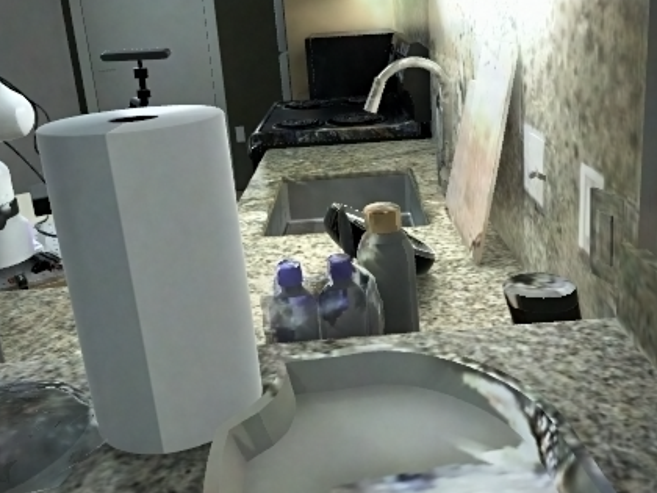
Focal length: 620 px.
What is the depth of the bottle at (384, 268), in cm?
78.8
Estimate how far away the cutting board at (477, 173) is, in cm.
120.7
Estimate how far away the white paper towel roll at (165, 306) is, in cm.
54.5
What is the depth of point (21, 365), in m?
0.698
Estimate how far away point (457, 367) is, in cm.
58.6
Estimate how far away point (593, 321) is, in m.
0.713
